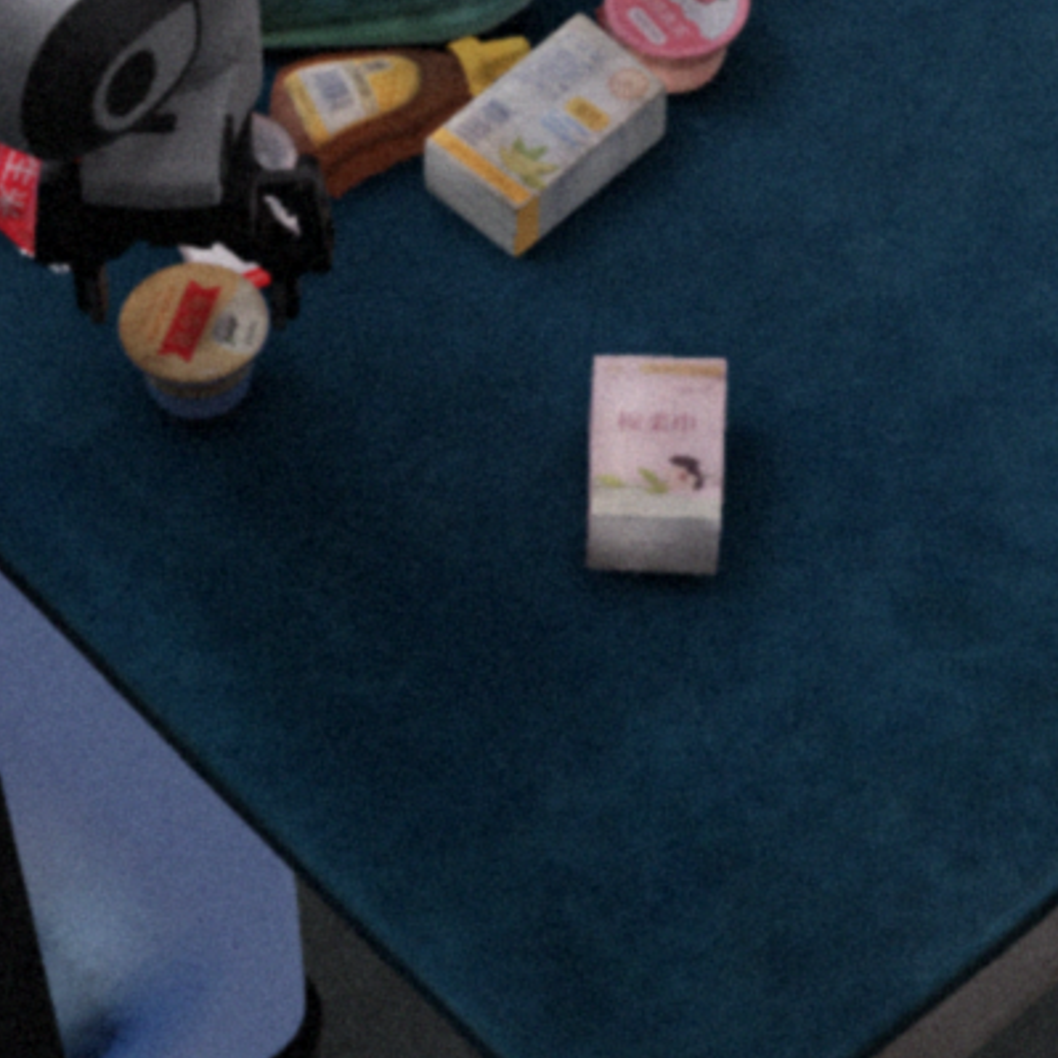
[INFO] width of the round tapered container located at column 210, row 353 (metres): 0.08
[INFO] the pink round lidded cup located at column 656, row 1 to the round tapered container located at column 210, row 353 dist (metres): 0.33
